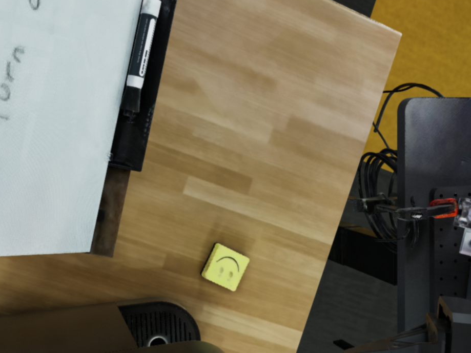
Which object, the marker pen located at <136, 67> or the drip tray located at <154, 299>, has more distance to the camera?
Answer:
drip tray
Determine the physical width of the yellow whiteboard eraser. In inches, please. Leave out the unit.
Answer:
2.2
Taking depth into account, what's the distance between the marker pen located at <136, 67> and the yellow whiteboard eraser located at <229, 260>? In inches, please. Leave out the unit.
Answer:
13.7
